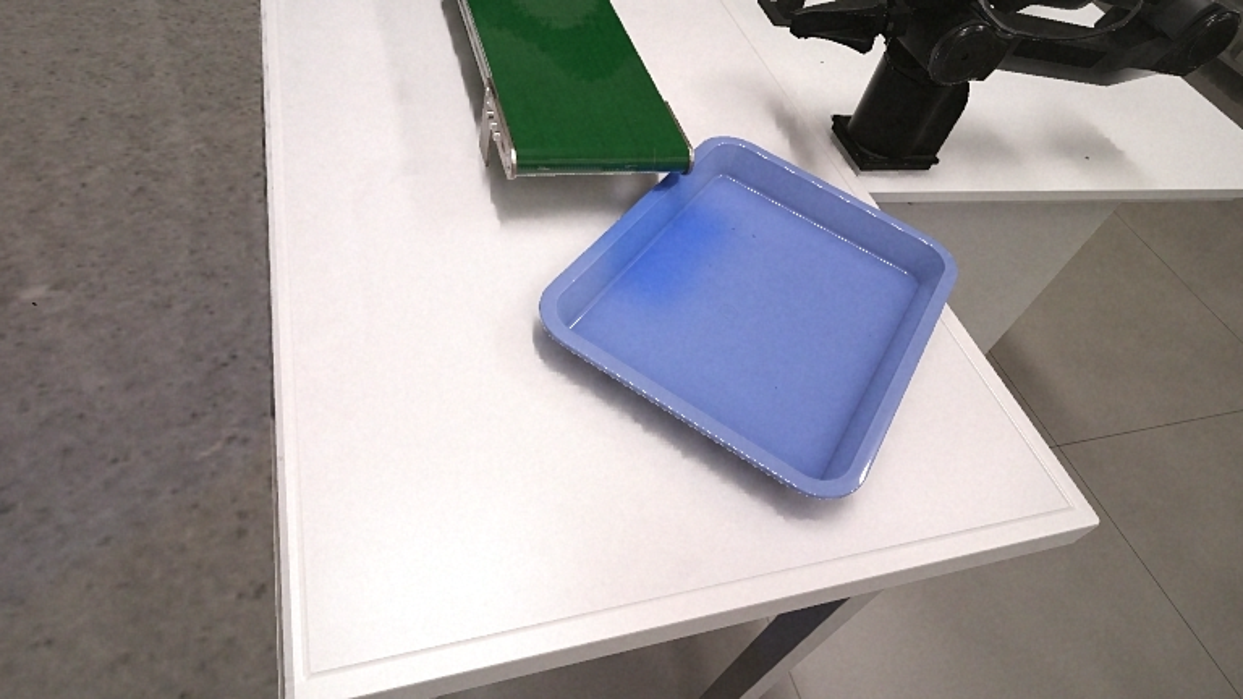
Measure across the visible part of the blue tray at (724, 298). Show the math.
Real span: about 25.2 cm
Edge pixels: (608, 229), (907, 387)
Apparent span = sqrt((907 - 608)^2 + (387 - 229)^2) = 338 px
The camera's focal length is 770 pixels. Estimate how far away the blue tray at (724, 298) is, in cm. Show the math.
Depth = focal length * real span / apparent span = 770 * 25.2 / 338 = 57.4 cm
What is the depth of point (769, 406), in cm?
56.0
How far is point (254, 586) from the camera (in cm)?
31.6
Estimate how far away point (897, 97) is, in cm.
73.9
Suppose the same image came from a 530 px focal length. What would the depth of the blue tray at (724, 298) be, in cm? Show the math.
Depth = focal length * real span / apparent span = 530 * 25.2 / 338 = 39.5 cm
